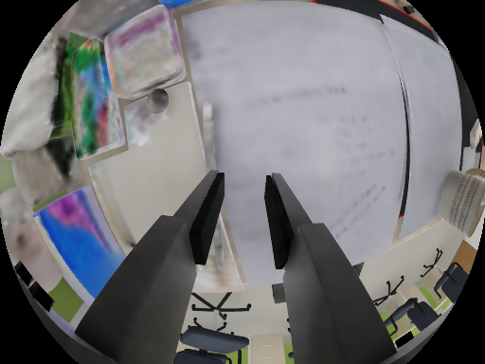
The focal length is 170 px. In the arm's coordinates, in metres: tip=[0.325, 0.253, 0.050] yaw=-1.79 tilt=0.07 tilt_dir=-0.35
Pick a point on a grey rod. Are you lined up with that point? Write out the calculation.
Grey rod: at (210, 144)
Spot straight below the gripper: (245, 162)
Offset right in the picture ≈ -0.026 m
Offset up in the picture ≈ 0.015 m
Picture right, in the arm's axes = (cos(yaw), sin(yaw)) = (cos(-1.79), sin(-1.79)) = (-0.217, -0.976)
Picture up, in the arm's axes = (-sin(yaw), cos(yaw)) = (0.976, -0.217)
Move = offset right × picture right + offset up × picture up = -0.026 × (-0.217, -0.976) + 0.015 × (0.976, -0.217) = (0.020, 0.022) m
Goal = tip + move = (0.325, 0.253) + (0.020, 0.022) = (0.345, 0.275) m
Length of the move = √(0.020² + 0.022²) = 0.030 m
Lined up (within 0.02 m)? 0.030 ≥ 0.02, so no
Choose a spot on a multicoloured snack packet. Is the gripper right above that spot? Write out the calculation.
Multicoloured snack packet: at (87, 92)
Spot straight below the gripper: (245, 162)
Offset right in the picture ≈ -0.149 m
Offset up in the picture ≈ 0.071 m
Picture right, in the arm's axes = (cos(yaw), sin(yaw)) = (cos(-1.79), sin(-1.79)) = (-0.217, -0.976)
Picture up, in the arm's axes = (-sin(yaw), cos(yaw)) = (0.976, -0.217)
Move = offset right × picture right + offset up × picture up = -0.149 × (-0.217, -0.976) + 0.071 × (0.976, -0.217) = (0.102, 0.130) m
Goal = tip + move = (0.325, 0.253) + (0.102, 0.130) = (0.427, 0.383) m
Length of the move = √(0.102² + 0.130²) = 0.165 m
Lined up (within 0.02 m)? 0.165 ≥ 0.02, so no
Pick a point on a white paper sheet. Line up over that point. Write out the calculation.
White paper sheet: at (428, 149)
Spot straight below the gripper: (245, 162)
Offset right in the picture ≈ 0.230 m
Offset up in the picture ≈ 0.039 m
Picture right, in the arm's axes = (cos(yaw), sin(yaw)) = (cos(-1.79), sin(-1.79)) = (-0.217, -0.976)
Picture up, in the arm's axes = (-sin(yaw), cos(yaw)) = (0.976, -0.217)
Move = offset right × picture right + offset up × picture up = 0.230 × (-0.217, -0.976) + 0.039 × (0.976, -0.217) = (-0.012, -0.233) m
Goal = tip + move = (0.325, 0.253) + (-0.012, -0.233) = (0.313, 0.020) m
Length of the move = √((-0.012)² + (-0.233)²) = 0.233 m
Lined up before the move (within 0.02 m)? 0.233 ≥ 0.02, so no
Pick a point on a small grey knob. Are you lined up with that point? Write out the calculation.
Small grey knob: at (156, 96)
Spot straight below the gripper: (245, 162)
Offset right in the picture ≈ -0.066 m
Offset up in the picture ≈ 0.052 m
Picture right, in the arm's axes = (cos(yaw), sin(yaw)) = (cos(-1.79), sin(-1.79)) = (-0.217, -0.976)
Picture up, in the arm's axes = (-sin(yaw), cos(yaw)) = (0.976, -0.217)
Move = offset right × picture right + offset up × picture up = -0.066 × (-0.217, -0.976) + 0.052 × (0.976, -0.217) = (0.065, 0.053) m
Goal = tip + move = (0.325, 0.253) + (0.065, 0.053) = (0.390, 0.306) m
Length of the move = √(0.065² + 0.053²) = 0.084 m
Lined up (within 0.02 m)? 0.084 ≥ 0.02, so no
